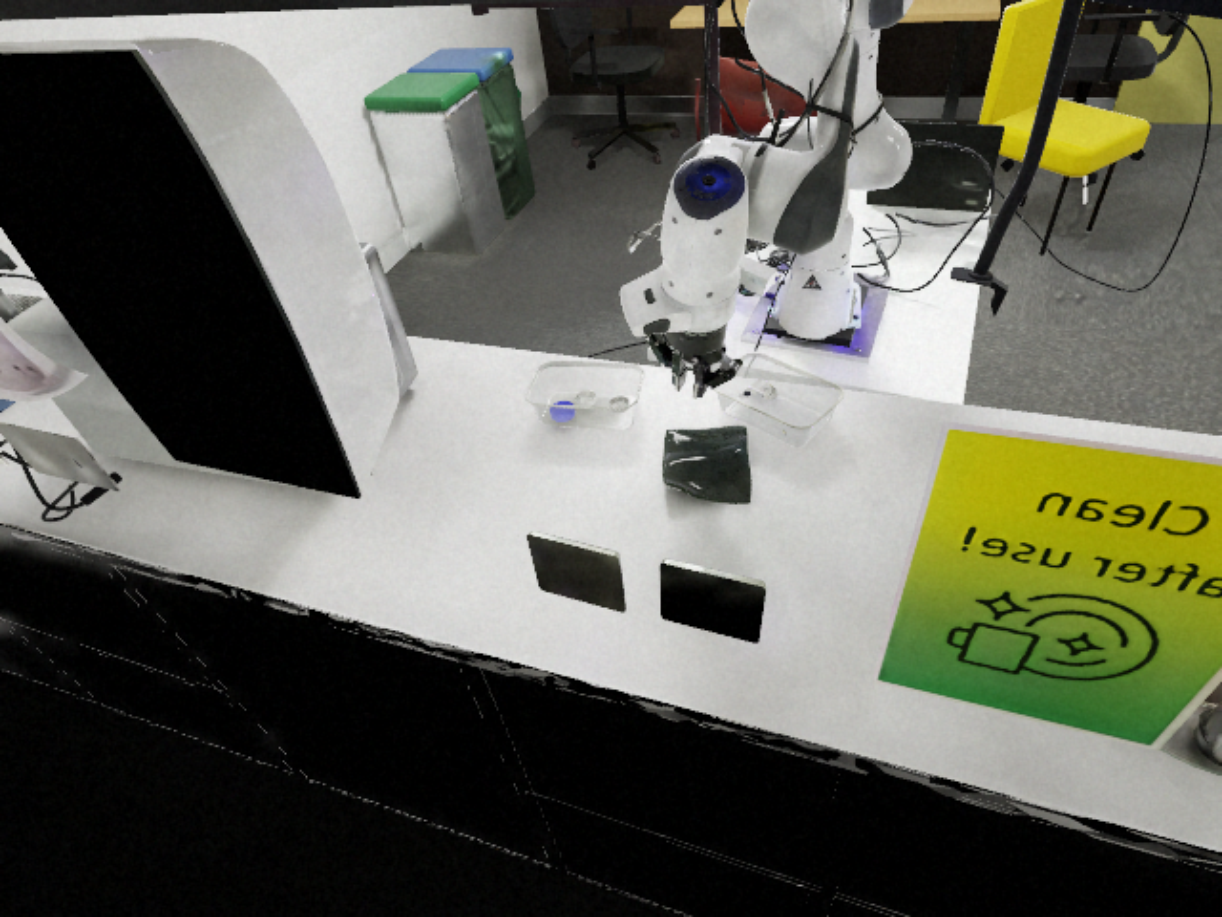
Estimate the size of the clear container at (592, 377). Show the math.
Actual span ≈ 17.8 cm
Edges: (527, 391), (639, 398)
Span in the image = sqrt((639 - 527)^2 + (398 - 391)^2) = 112 px
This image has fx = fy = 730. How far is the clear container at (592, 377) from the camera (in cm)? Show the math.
Distance from the camera = focal length * actual span / span in the image = 730 * 17.8 / 112 = 116.0 cm
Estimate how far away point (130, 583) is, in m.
1.092
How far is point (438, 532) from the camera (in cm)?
100.0
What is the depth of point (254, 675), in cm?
119.5
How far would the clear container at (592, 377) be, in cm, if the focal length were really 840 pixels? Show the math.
Distance from the camera = focal length * actual span / span in the image = 840 * 17.8 / 112 = 133.5 cm
